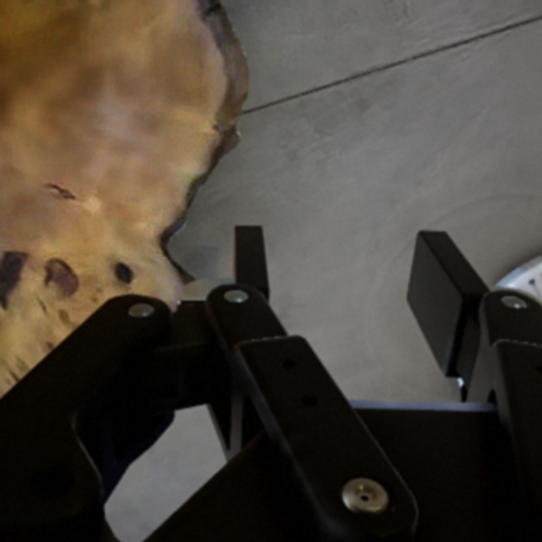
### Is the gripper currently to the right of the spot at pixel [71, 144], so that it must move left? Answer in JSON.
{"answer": true}

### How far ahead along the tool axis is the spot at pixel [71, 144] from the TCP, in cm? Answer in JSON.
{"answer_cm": 5.2}

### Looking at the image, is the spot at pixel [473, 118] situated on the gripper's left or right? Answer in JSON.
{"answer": "right"}

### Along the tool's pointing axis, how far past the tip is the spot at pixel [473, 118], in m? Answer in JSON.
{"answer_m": 0.095}

